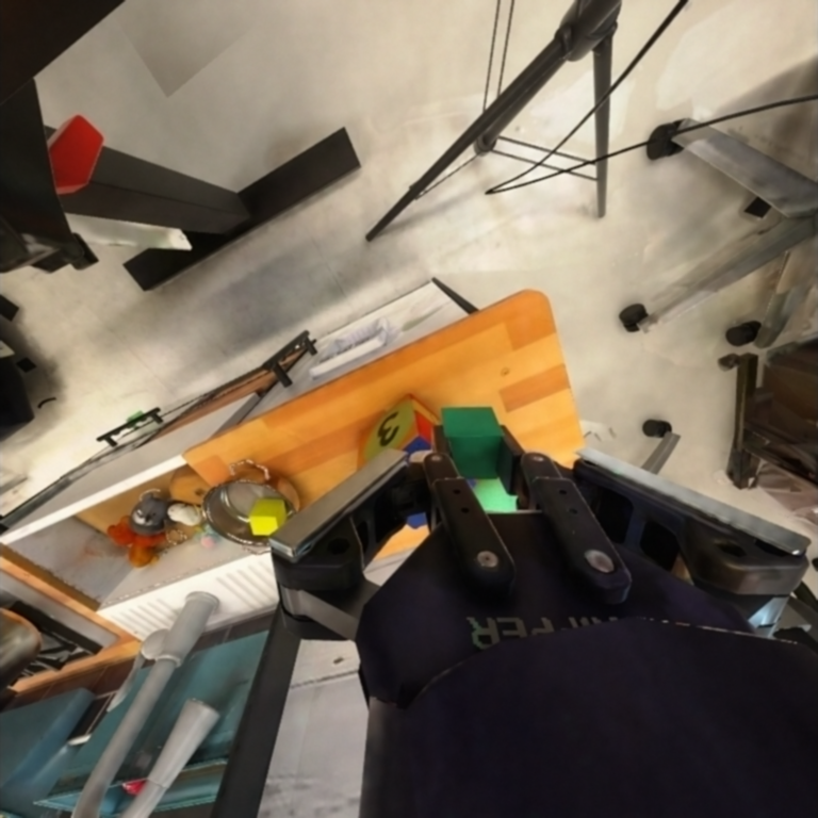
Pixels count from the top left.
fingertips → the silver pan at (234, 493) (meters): 0.306
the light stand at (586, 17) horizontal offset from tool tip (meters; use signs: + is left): -0.130
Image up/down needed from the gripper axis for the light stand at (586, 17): up
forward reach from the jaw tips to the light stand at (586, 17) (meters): 0.237
